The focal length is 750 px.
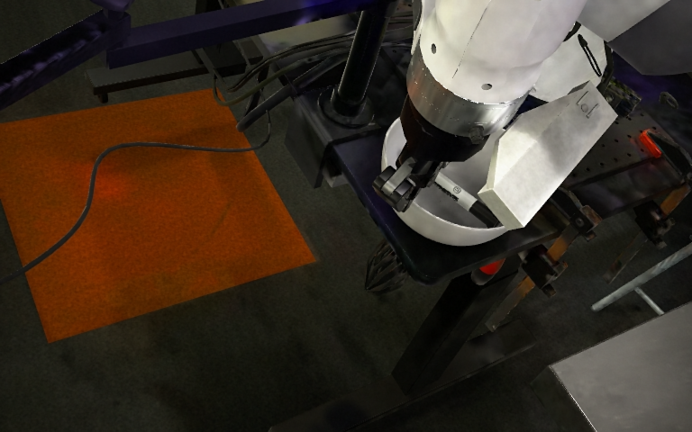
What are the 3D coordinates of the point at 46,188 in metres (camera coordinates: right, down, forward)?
(-0.699, -0.064, 1.758)

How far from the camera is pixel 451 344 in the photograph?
4.358ft

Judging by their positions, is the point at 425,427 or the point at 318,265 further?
the point at 318,265

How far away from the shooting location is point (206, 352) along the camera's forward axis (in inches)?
63.14

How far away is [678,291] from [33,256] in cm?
163.9

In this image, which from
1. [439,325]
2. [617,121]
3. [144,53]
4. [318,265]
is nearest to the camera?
[144,53]

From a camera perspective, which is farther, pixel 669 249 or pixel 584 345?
pixel 669 249

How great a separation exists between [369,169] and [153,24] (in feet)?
1.02

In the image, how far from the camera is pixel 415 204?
741mm

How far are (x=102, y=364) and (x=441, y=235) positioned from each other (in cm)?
101.4

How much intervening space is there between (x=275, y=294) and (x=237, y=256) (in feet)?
0.43

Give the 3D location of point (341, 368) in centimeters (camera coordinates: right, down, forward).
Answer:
(-1.1, 33.6, 165.7)

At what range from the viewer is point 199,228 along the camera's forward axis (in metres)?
1.79

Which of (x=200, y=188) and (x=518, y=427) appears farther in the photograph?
(x=200, y=188)

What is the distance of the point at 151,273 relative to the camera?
5.538 ft

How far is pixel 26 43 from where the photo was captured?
2025 millimetres

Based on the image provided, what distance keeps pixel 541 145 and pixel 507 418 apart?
1255mm

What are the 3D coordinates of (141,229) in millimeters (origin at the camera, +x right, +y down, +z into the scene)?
(-477, 30, 1752)

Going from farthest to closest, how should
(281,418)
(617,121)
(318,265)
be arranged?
(318,265) > (281,418) > (617,121)

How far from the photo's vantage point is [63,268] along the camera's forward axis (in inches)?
64.65

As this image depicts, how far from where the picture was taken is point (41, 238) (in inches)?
65.96

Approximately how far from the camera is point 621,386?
607 mm

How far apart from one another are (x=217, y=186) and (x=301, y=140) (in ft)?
3.34
